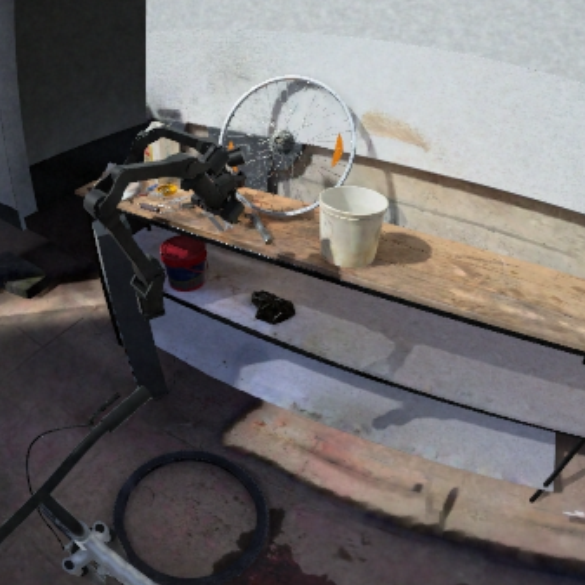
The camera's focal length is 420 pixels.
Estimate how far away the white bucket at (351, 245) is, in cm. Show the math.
Actual span ≈ 19.2 cm
Opposite edges: (321, 226), (381, 226)
Apparent span = 381 − 321 = 60 px
Distance = focal length × actual span / apparent span = 420 × 19.2 / 60 = 134.4 cm
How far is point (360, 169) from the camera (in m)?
1.728
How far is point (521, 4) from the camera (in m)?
1.170
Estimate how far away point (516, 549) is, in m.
1.368
